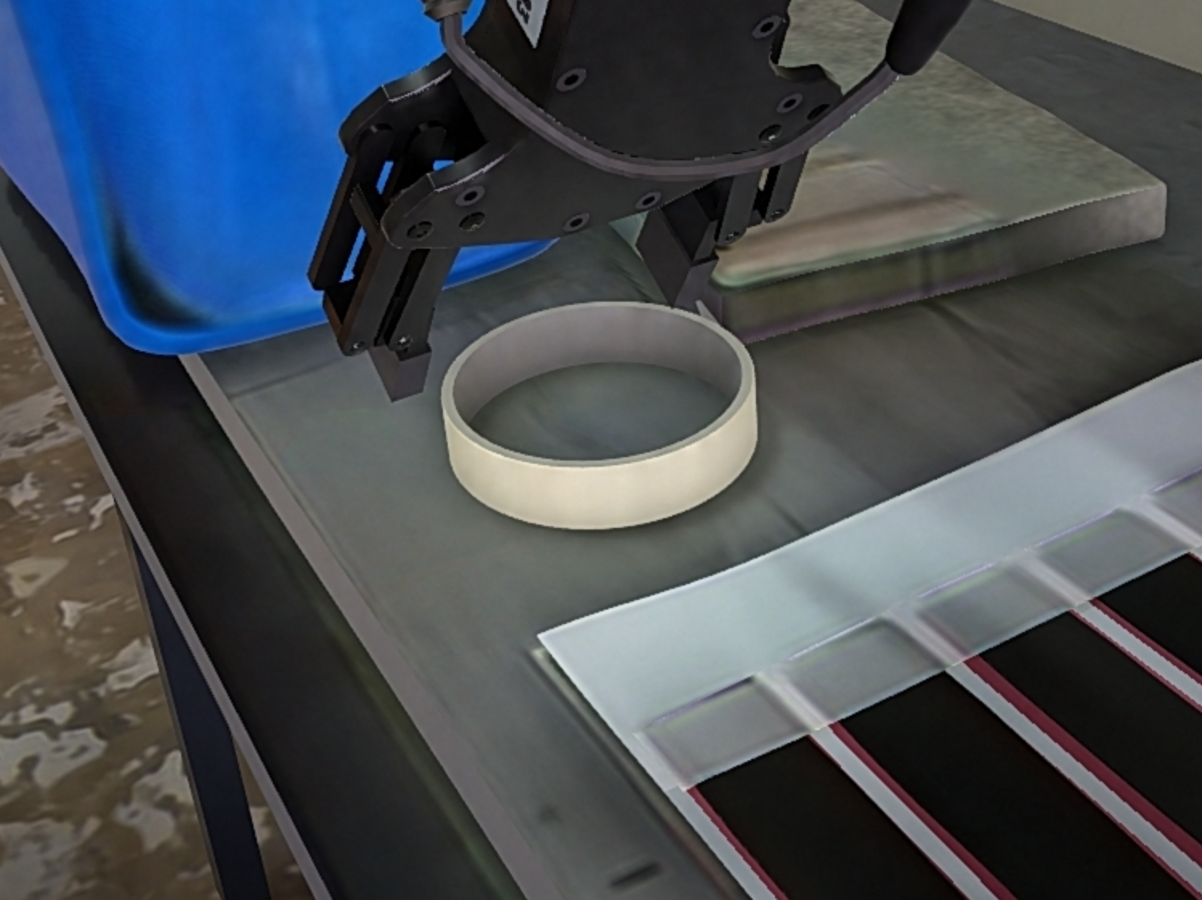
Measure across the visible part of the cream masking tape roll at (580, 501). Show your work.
Physical size: about 8.0 cm
Opposite edges: (446, 430), (755, 399)
Size in pixels = sqrt((755 - 446)^2 + (430 - 399)^2) = 311 px
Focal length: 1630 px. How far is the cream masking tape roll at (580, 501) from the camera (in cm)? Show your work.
Depth = focal length * physical size / size in pixels = 1630 * 8.0 / 311 = 41.9 cm
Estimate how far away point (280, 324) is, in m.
0.502
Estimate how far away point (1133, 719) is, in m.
0.324
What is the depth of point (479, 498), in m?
0.425
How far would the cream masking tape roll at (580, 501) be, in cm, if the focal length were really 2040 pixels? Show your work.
Depth = focal length * physical size / size in pixels = 2040 * 8.0 / 311 = 52.5 cm
